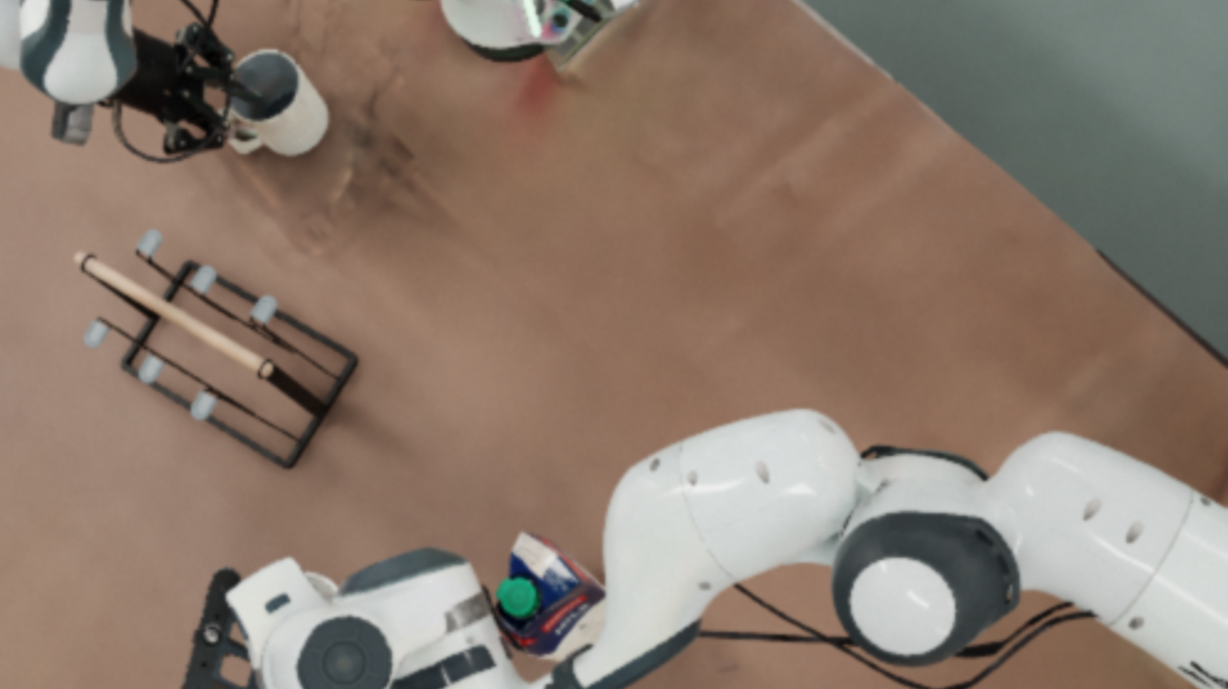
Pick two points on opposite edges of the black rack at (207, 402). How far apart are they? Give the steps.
True size ≈ 29.4 cm
Edge pixels: (74, 258), (326, 415)
Size in the image = √((326 - 74)² + (415 - 258)²) = 297 px
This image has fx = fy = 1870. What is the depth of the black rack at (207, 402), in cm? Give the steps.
Depth = focal length × true size / size in the image = 1870 × 29.4 / 297 = 185.1 cm
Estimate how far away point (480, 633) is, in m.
1.448
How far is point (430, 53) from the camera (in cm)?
199.5
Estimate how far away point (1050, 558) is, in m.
1.242
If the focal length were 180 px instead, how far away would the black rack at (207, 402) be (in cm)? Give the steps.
Depth = focal length × true size / size in the image = 180 × 29.4 / 297 = 17.8 cm
